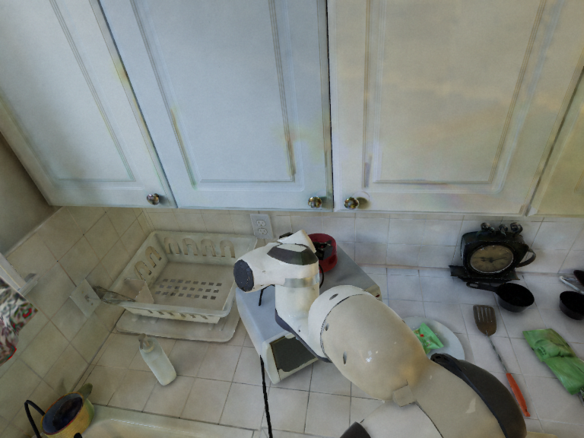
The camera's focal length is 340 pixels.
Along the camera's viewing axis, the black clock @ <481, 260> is 109 cm out.
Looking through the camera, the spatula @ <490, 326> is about 102 cm away.
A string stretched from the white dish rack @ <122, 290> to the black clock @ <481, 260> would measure 118 cm.
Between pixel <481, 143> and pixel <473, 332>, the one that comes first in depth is pixel <481, 143>.
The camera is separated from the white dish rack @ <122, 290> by 115 cm.
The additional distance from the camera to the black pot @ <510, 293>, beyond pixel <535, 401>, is 25 cm.
